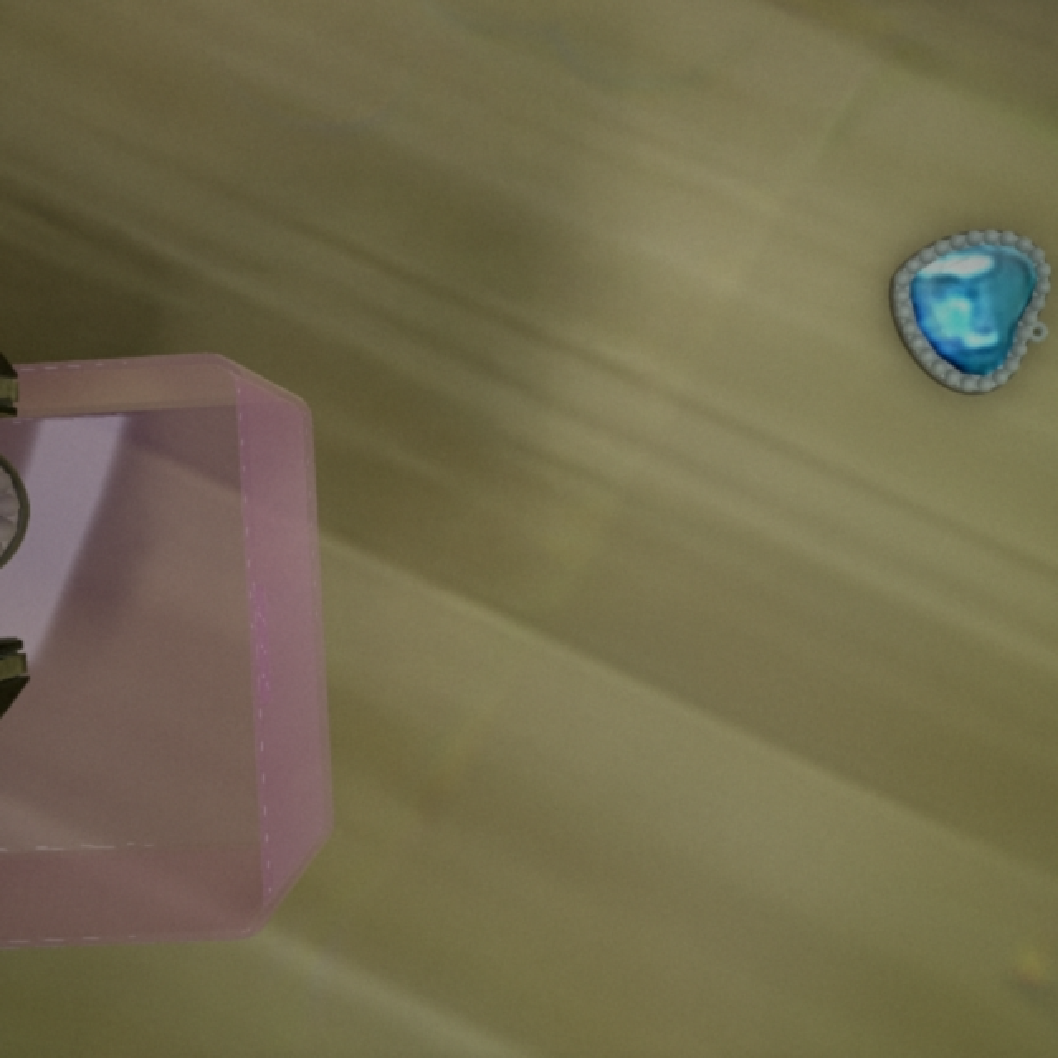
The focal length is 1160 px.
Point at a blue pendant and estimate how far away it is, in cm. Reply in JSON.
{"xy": [971, 344], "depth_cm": 23.2}
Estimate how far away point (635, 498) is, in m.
0.242
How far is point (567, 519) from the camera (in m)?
0.242
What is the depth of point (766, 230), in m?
0.240
